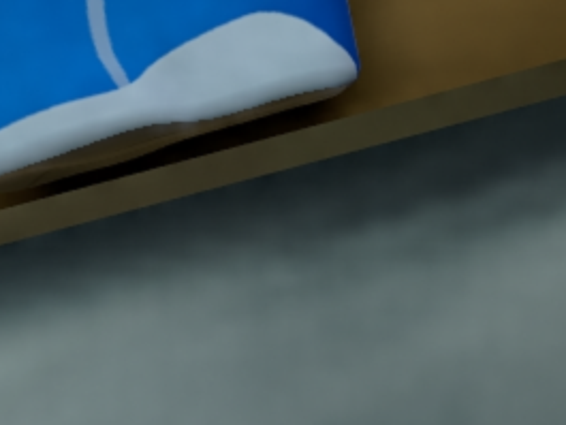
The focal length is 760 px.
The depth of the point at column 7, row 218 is 0.101 meters.
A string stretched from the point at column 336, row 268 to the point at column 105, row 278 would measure 0.059 meters.
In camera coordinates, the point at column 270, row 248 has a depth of 0.192 meters.
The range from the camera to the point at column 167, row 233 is 0.193 meters.
